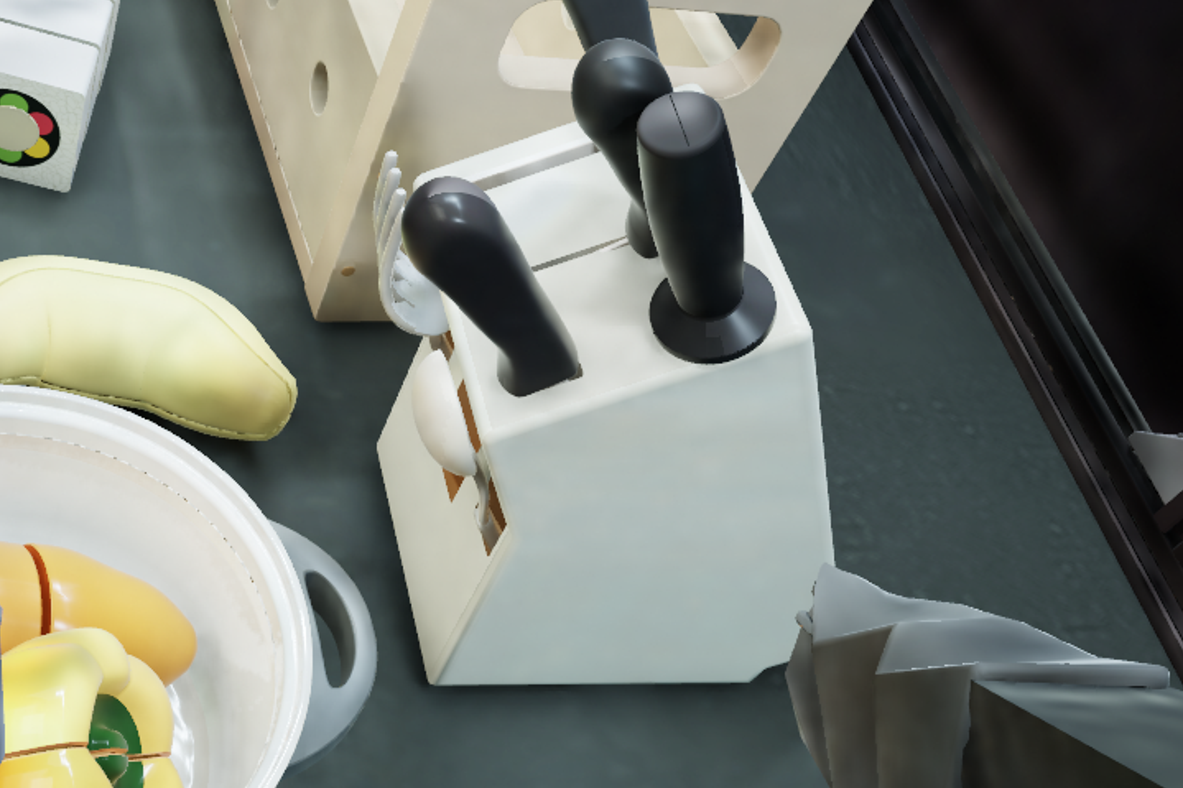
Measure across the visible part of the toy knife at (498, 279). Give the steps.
Real size: about 1.4 cm
Edge pixels: (457, 305), (527, 262)
Size in the image = sqrt((527 - 457)^2 + (305 - 262)^2) = 82 px
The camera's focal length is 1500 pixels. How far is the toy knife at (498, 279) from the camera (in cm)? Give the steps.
Depth = focal length * real size / size in the image = 1500 * 1.4 / 82 = 25.6 cm
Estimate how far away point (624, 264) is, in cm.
29.5
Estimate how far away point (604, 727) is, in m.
0.377
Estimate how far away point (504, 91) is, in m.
0.380
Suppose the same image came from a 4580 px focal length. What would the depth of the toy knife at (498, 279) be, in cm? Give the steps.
Depth = focal length * real size / size in the image = 4580 * 1.4 / 82 = 78.2 cm
